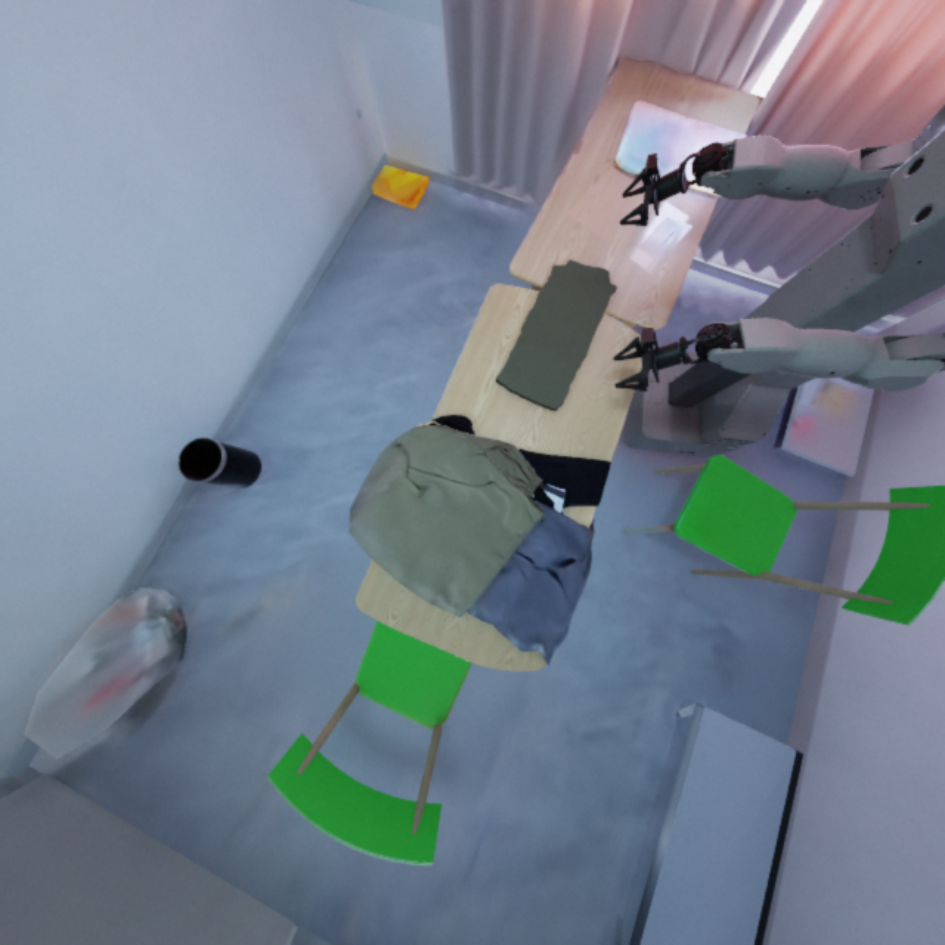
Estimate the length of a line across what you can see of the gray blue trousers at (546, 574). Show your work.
Actual size ≈ 38.7 cm
Opposite edges: (507, 639), (578, 522)
Apparent size = sqrt((578 - 507)^2 + (639 - 522)^2) = 137 px
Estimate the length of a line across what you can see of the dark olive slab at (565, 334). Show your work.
Actual size ≈ 24.2 cm
Opposite edges: (527, 315), (589, 346)
Apparent size = sqrt((589 - 527)^2 + (346 - 315)^2) = 69 px
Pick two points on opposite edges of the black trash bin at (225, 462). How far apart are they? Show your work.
Actual size ≈ 22.1 cm
Opposite edges: (215, 485), (223, 443)
Apparent size = sqrt((223 - 215)^2 + (485 - 443)^2) = 43 px
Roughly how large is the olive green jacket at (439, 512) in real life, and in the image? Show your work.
Actual size ≈ 49.6 cm
Opposite edges: (389, 575), (498, 440)
Apparent size = sqrt((498 - 389)^2 + (575 - 440)^2) = 174 px
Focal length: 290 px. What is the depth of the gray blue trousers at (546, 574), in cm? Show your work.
Depth = focal length * actual size / apparent size = 290 * 38.7 / 137 = 81.9 cm
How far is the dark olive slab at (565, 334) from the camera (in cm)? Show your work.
Depth = focal length * actual size / apparent size = 290 * 24.2 / 69 = 101.7 cm
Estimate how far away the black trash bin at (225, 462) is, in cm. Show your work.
Depth = focal length * actual size / apparent size = 290 * 22.1 / 43 = 149.0 cm
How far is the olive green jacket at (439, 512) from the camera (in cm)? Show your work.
Depth = focal length * actual size / apparent size = 290 * 49.6 / 174 = 82.7 cm
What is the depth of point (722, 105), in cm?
119.5
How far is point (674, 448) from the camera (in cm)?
154.1
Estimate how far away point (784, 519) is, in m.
1.19
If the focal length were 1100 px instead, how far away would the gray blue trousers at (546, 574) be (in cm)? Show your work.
Depth = focal length * actual size / apparent size = 1100 * 38.7 / 137 = 310.7 cm
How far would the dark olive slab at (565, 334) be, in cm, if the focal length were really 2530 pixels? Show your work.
Depth = focal length * actual size / apparent size = 2530 * 24.2 / 69 = 887.3 cm
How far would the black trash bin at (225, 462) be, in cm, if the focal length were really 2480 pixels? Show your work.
Depth = focal length * actual size / apparent size = 2480 * 22.1 / 43 = 1274.6 cm
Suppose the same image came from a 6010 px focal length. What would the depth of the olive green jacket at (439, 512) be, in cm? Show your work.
Depth = focal length * actual size / apparent size = 6010 * 49.6 / 174 = 1713.2 cm
